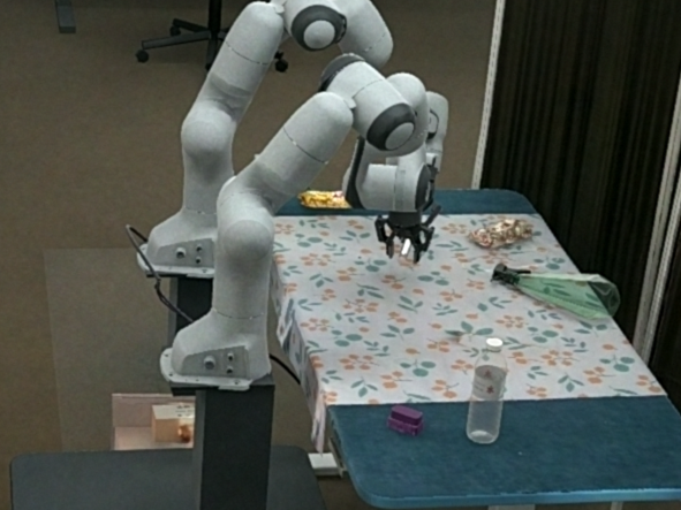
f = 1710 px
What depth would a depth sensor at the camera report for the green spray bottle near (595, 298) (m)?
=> Roughly 3.76 m.
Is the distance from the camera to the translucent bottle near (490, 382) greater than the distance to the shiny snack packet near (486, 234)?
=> No.
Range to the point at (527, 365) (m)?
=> Roughly 3.59 m.
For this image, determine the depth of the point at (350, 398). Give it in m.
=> Roughly 3.40 m.
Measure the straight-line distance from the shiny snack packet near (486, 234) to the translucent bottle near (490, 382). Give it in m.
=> Roughly 0.92 m.
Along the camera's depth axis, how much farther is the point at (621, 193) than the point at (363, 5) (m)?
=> Roughly 0.75 m.
